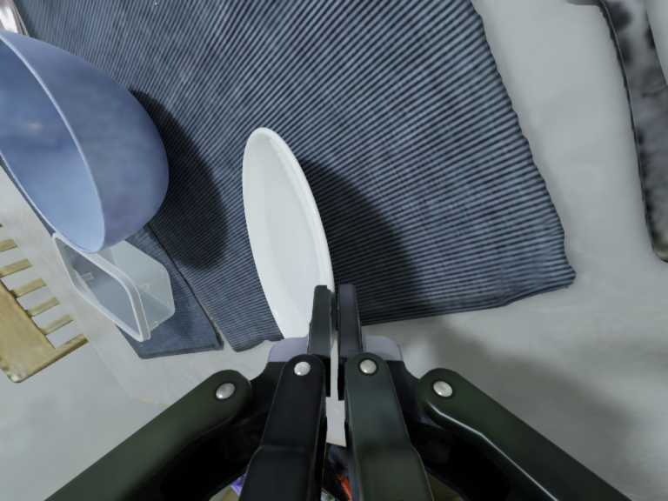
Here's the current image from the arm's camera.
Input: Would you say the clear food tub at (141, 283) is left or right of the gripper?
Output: left
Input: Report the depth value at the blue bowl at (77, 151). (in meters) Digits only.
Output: 0.256
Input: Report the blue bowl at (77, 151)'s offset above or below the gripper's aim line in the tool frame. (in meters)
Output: 0.041 up
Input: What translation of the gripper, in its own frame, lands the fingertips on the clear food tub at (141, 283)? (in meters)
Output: 0.211 left, then 0.093 down, then 0.153 forward
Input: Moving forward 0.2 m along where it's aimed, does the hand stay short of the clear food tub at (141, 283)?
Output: no
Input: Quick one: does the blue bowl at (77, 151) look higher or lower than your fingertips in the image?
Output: higher
